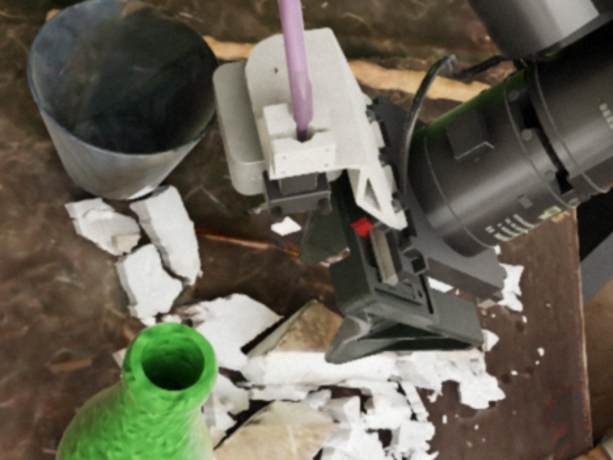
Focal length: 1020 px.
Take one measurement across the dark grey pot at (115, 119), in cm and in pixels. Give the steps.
Real span ≈ 9.6 cm
Opposite edges: (90, 0), (167, 174)
Apparent span = √((167 - 90)² + (174 - 0)²) = 190 px
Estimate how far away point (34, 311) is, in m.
0.520
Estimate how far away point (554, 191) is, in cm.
38.5
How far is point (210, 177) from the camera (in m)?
0.582
